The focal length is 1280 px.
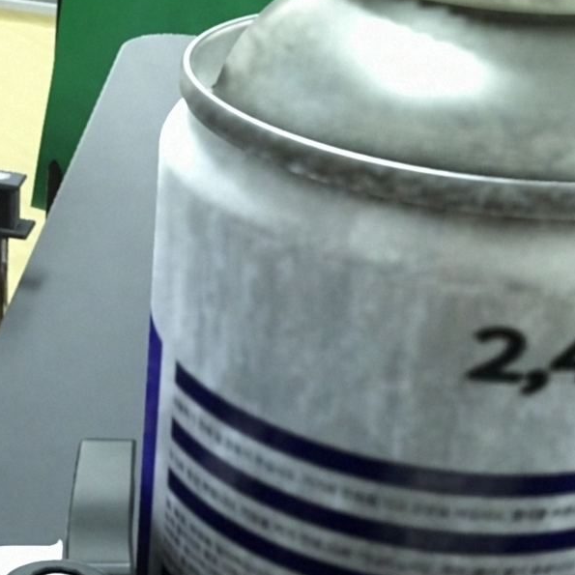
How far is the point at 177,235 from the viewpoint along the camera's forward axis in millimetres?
123

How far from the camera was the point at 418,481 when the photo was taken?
0.114 m

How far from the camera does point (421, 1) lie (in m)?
0.114

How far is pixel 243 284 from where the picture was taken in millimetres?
115

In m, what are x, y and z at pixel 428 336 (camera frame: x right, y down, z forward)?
(0.012, 0.004, 0.108)

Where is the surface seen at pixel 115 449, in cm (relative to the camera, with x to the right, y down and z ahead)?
(-2.1, 1.9, 15.2)

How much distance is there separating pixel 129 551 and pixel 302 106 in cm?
4.8

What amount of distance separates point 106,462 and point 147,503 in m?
0.011

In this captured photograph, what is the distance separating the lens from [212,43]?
13.6cm

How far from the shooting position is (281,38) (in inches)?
4.71

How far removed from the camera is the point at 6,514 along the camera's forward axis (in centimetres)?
45.8

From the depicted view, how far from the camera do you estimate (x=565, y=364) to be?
11.0 centimetres

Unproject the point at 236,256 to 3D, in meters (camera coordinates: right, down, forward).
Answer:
(-0.005, -0.003, 0.115)

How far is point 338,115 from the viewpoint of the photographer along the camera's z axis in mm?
112
